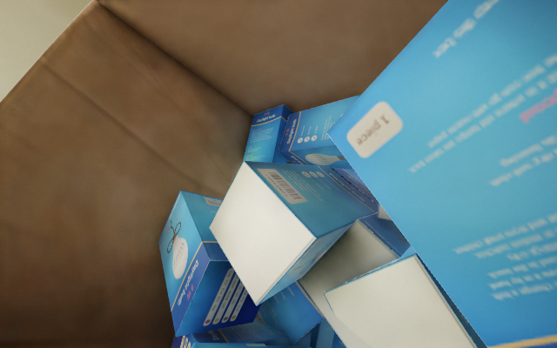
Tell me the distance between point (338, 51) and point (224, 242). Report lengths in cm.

22.0 cm

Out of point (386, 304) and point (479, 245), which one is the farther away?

Point (386, 304)

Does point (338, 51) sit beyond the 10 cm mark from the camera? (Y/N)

Y

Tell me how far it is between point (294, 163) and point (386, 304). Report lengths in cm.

23.2 cm

